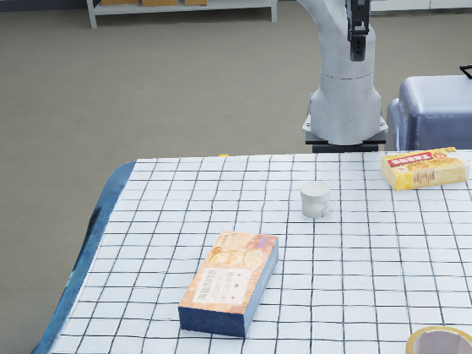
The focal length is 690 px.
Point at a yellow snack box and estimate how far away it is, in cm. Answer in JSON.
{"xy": [401, 178], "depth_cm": 129.0}
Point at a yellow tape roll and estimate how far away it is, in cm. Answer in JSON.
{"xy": [454, 344], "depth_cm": 92.5}
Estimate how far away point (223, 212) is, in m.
1.276
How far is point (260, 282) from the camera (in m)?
1.046
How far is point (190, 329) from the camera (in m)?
1.013
